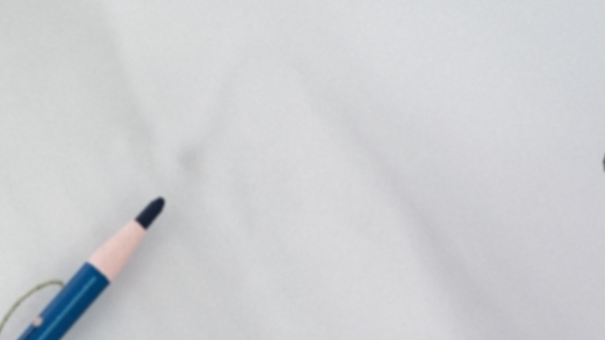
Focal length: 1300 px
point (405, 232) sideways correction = 4.5 cm right.
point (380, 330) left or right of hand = Right.
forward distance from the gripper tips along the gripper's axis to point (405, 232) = 13.1 cm.
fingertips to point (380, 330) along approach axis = 11.4 cm.
